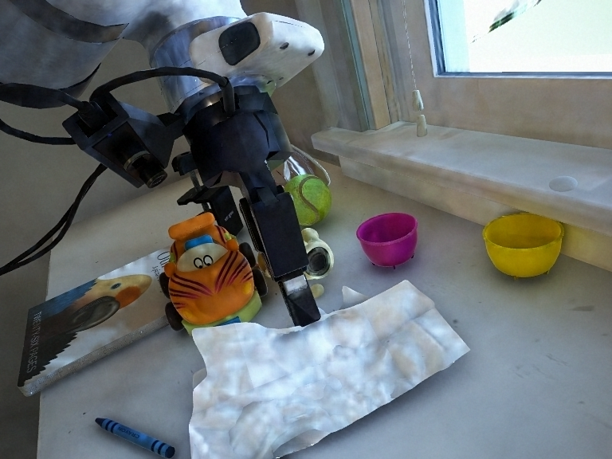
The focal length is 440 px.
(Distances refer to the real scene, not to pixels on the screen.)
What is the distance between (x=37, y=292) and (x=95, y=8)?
0.72 metres

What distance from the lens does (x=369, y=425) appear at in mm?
281

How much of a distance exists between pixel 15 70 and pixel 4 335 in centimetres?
70.5

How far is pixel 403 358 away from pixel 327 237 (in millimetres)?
235

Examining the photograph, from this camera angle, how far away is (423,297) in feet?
1.09

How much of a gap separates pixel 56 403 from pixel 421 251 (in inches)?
14.26

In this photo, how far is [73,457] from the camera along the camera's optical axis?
322 millimetres

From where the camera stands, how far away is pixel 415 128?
1.790 ft

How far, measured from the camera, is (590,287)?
33.6cm

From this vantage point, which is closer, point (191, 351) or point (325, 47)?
point (191, 351)

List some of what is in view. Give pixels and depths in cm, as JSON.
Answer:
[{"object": "orange toy car", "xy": [219, 275], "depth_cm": 39.4}, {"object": "magenta plastic cup", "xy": [395, 238], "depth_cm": 45.5}, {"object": "blue crayon", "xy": [121, 433], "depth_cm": 32.0}, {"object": "yellow plastic cup", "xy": [542, 240], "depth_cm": 37.9}, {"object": "white crumpled paper", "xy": [360, 343], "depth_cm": 32.8}, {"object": "glossy book", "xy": [72, 331], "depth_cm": 45.5}]

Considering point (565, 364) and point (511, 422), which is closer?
point (511, 422)

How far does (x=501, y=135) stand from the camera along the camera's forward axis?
0.45m

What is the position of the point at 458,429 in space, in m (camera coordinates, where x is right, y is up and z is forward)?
(0.091, -0.120, 0.262)

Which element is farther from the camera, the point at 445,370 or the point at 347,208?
the point at 347,208

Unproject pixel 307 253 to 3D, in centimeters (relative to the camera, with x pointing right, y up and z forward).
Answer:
(0.2, -2.2, 39.4)

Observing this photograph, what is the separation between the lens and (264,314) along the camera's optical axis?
0.41m

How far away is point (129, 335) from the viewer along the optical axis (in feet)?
1.39
